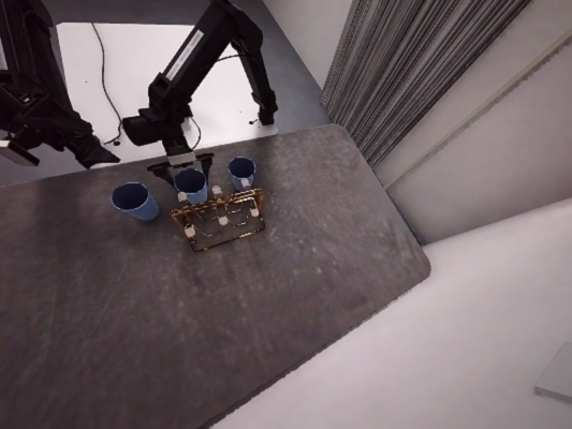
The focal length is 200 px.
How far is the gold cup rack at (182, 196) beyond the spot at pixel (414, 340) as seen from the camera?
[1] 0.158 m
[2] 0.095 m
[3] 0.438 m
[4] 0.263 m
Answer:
1
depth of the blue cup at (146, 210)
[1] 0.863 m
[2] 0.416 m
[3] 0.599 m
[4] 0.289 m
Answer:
3
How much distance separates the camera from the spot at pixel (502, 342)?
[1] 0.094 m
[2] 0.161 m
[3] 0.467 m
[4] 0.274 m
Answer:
4
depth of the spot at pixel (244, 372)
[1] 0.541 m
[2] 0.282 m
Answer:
1
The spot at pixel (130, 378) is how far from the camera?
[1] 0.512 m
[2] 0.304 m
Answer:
1
